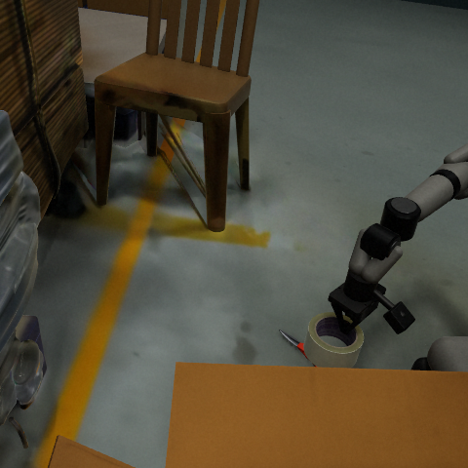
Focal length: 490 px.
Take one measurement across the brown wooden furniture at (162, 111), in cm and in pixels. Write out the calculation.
Actual span ≈ 48.2 cm
Opposite edges: (94, 108), (248, 116)
Apparent span = √((248 - 94)² + (116 - 108)²) = 154 px
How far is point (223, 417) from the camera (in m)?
0.709
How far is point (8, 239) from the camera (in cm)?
80.4
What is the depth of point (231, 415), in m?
0.713
